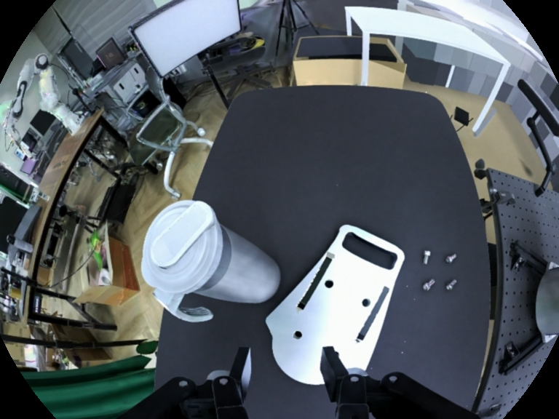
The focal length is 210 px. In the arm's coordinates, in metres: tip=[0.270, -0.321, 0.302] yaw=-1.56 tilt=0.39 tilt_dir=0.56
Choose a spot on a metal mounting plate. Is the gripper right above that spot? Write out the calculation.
Metal mounting plate: at (359, 337)
Where the gripper would land: (309, 325)
Gap right in the image ≈ 0.081 m
Gap up in the image ≈ -0.028 m
Image right, in the arm's axes = (cos(yaw), sin(yaw)) = (cos(-1.56), sin(-1.56)) = (0.011, -1.000)
Image up, in the arm's axes = (-sin(yaw), cos(yaw)) = (1.000, 0.011)
Move = gap right × image right + gap up × image up = 0.081 × (0.011, -1.000) + (-0.028) × (1.000, 0.011) = (-0.027, -0.081) m
Target = tip + move = (0.270, -0.321) + (-0.027, -0.081) = (0.243, -0.402) m
Distance to move = √((-0.027)² + (-0.081)²) = 0.085 m
Lined up (within 0.02 m)? 0.085 ≥ 0.02, so no
